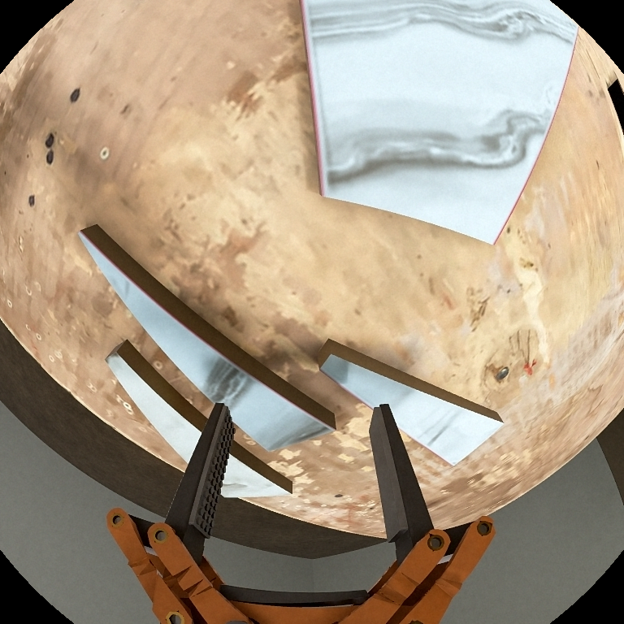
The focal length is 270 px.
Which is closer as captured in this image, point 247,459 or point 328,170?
point 328,170

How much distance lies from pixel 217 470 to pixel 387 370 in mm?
121

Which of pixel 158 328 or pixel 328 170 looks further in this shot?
pixel 158 328

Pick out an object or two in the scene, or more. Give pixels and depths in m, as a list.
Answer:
- tapered marble offcut (187, 343): 0.147 m
- tapered tile offcut (434, 411): 0.185 m

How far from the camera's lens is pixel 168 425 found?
0.184 m

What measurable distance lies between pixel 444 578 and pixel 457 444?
7.91 inches

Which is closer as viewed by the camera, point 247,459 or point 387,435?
point 387,435

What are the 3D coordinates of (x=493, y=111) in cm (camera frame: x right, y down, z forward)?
(9.4, -10.3, 8.9)

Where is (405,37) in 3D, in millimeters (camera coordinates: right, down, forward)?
(44, -129, 74)

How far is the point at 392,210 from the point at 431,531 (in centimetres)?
13.1

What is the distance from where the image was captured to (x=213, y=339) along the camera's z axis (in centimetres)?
15.4

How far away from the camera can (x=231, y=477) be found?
22.3 centimetres

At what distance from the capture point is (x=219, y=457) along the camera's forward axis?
102 mm

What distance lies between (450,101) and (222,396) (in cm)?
21.6

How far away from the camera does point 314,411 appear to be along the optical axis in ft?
0.604

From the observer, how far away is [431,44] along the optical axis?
0.245 feet

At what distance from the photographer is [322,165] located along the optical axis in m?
0.107

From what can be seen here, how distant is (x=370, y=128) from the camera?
0.099m
